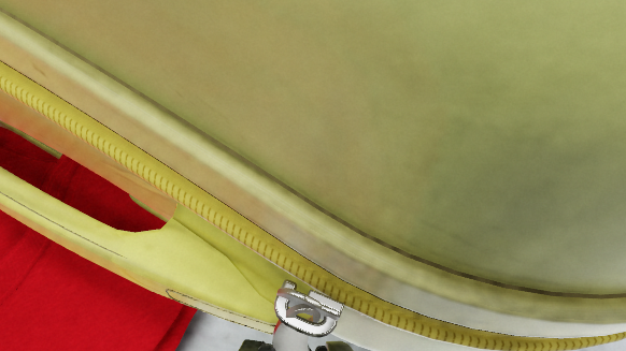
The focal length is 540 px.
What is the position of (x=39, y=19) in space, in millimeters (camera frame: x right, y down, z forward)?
(-52, -30, 102)

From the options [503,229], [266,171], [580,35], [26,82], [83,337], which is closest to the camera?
[580,35]

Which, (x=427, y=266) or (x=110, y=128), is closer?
(x=427, y=266)

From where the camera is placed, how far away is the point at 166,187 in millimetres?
118

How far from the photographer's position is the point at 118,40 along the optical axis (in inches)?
3.56

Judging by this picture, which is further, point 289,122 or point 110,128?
point 110,128

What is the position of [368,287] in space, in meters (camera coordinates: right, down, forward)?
(0.010, 0.021, 0.101)

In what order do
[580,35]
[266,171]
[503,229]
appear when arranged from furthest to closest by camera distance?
1. [266,171]
2. [503,229]
3. [580,35]

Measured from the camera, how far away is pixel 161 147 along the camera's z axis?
4.15 inches

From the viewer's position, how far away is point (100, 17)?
8.8 centimetres

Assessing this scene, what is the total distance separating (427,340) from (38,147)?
18.2 cm

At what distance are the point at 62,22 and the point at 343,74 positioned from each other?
2.43 inches

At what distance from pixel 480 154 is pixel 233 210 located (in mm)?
62

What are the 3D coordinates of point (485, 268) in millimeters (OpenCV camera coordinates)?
(28, 15, 87)

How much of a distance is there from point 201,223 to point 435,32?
0.384 ft

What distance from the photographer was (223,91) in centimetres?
8.3

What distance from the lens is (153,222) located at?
222 mm

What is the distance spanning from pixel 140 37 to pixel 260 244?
0.160 ft

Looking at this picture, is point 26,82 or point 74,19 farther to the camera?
point 26,82

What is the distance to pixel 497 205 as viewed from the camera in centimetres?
7.0

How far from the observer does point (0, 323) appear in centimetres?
20.4

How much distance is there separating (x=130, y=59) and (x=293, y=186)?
3.6cm

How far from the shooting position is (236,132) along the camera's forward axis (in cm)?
9.1
